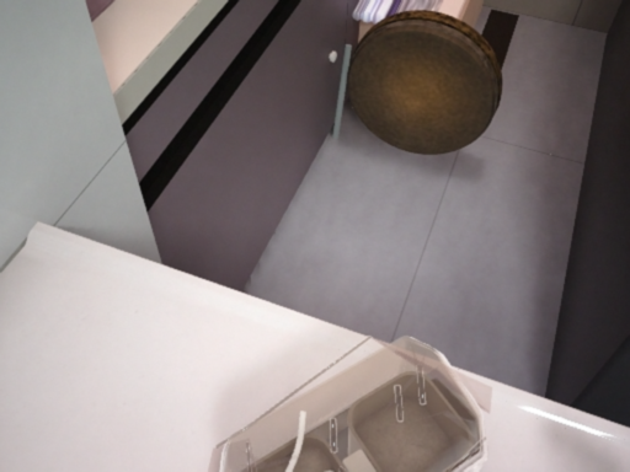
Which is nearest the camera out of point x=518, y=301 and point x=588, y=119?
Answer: Point x=518, y=301
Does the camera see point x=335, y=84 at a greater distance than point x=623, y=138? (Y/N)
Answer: Y
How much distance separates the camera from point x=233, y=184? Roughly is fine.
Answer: 1.2 m
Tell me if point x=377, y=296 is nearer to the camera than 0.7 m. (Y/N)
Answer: N
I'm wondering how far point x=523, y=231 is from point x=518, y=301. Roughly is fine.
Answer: 0.2 m
